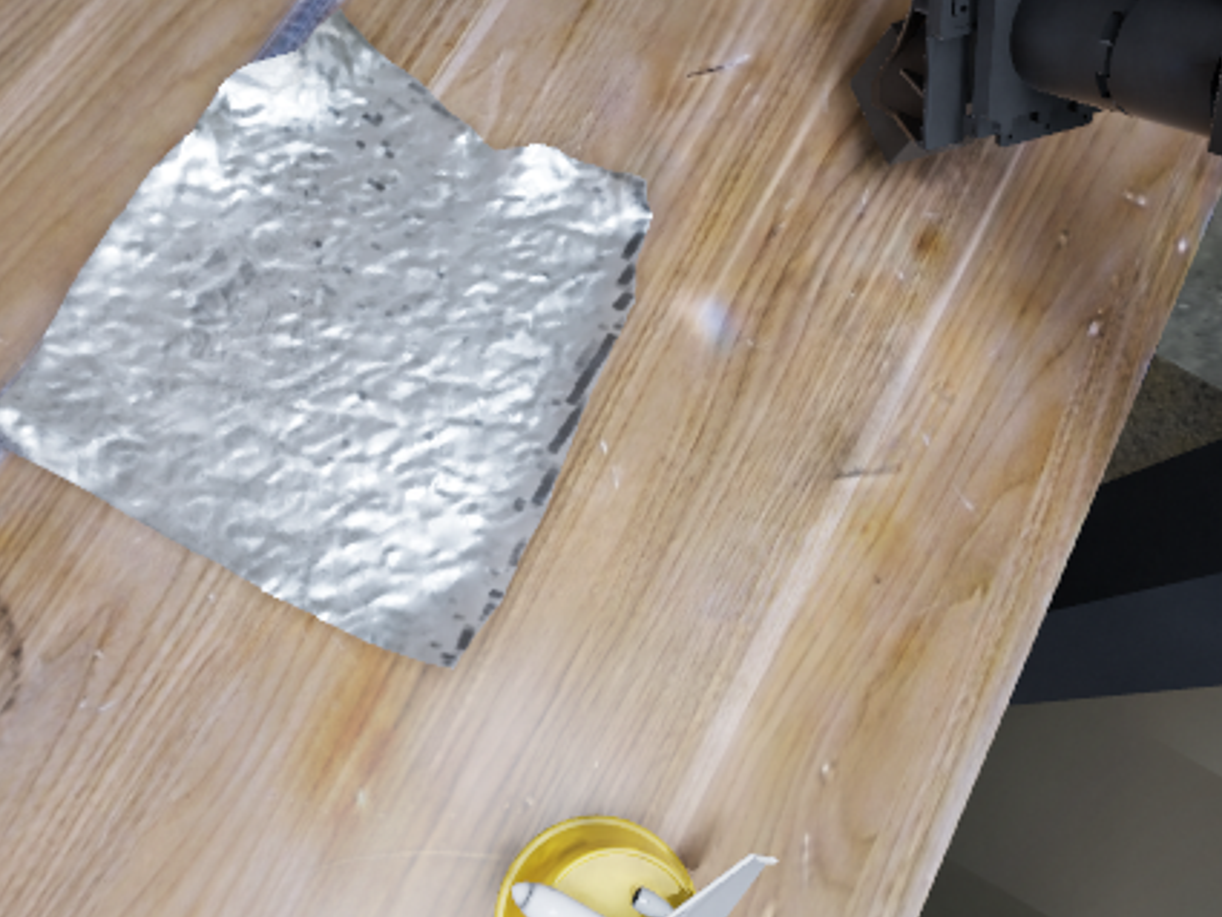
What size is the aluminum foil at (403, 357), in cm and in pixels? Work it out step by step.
Real size ~ 24.3 cm
Edges: (128, 204), (569, 449)
Size in pixels = sqrt((569 - 128)**2 + (449 - 204)**2) = 504 px
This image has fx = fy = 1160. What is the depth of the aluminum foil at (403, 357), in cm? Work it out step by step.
Depth = focal length * real size / size in pixels = 1160 * 24.3 / 504 = 55.9 cm
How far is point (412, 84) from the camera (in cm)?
60.2
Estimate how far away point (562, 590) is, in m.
0.54
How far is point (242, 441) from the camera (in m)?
0.54
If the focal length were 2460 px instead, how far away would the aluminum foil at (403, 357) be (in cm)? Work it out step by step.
Depth = focal length * real size / size in pixels = 2460 * 24.3 / 504 = 118.6 cm
